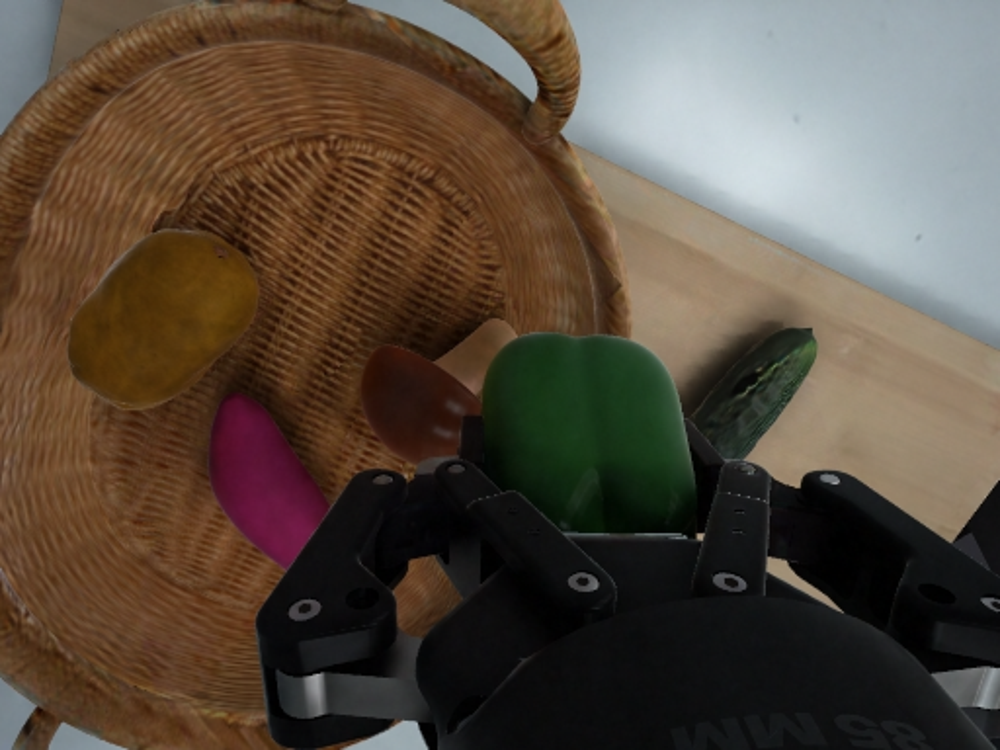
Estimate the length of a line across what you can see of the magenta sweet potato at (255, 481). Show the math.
True size ~ 4.4 cm
Opposite edges: (220, 506), (296, 454)
Size in pixels = sqrt((296 - 220)**2 + (506 - 454)**2) = 92 px
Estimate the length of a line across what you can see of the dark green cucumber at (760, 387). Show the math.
True size ~ 3.4 cm
Opposite edges: (732, 365), (785, 407)
Size in pixels = sqrt((785 - 732)**2 + (407 - 365)**2) = 68 px
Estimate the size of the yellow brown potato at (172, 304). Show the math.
True size ~ 8.7 cm
Opposite edges: (88, 389), (231, 246)
Size in pixels = sqrt((231 - 88)**2 + (389 - 246)**2) = 202 px
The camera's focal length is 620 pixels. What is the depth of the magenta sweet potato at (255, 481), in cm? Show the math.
Depth = focal length * true size / size in pixels = 620 * 4.4 / 92 = 29.7 cm
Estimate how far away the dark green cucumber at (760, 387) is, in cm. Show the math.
Depth = focal length * true size / size in pixels = 620 * 3.4 / 68 = 31.0 cm
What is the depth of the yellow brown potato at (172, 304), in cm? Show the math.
Depth = focal length * true size / size in pixels = 620 * 8.7 / 202 = 26.7 cm
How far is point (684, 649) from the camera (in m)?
0.069
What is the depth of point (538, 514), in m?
0.131
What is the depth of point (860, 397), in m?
0.359
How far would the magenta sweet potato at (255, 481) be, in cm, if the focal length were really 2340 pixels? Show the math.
Depth = focal length * true size / size in pixels = 2340 * 4.4 / 92 = 111.9 cm
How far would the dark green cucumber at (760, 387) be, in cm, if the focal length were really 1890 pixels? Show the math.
Depth = focal length * true size / size in pixels = 1890 * 3.4 / 68 = 94.5 cm
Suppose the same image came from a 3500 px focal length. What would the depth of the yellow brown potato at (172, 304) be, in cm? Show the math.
Depth = focal length * true size / size in pixels = 3500 * 8.7 / 202 = 150.7 cm
